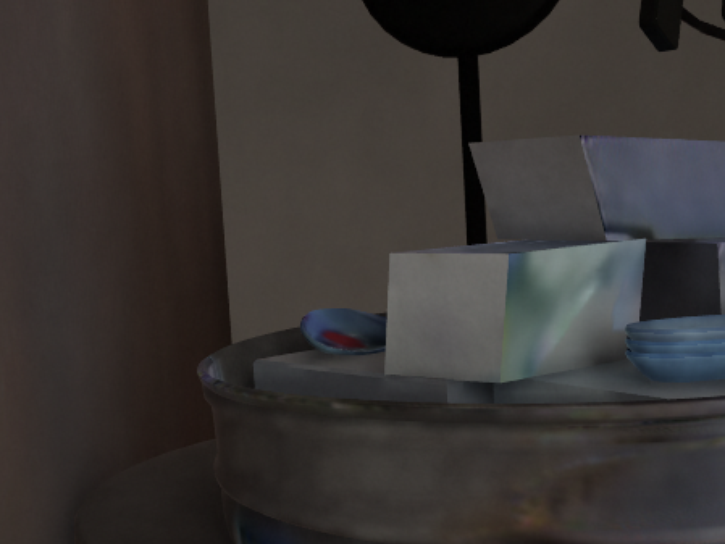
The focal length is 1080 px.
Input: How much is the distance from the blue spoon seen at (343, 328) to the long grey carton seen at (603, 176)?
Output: 177 mm.
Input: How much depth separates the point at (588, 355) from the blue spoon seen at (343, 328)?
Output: 98 mm.
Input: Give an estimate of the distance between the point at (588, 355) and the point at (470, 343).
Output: 59 mm.
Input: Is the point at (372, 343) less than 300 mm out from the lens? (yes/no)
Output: No.
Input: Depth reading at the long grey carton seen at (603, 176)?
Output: 467 mm.
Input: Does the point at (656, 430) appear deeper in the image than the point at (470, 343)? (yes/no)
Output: No.
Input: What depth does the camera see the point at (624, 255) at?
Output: 483 mm.
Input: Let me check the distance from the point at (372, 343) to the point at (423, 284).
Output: 116 mm.
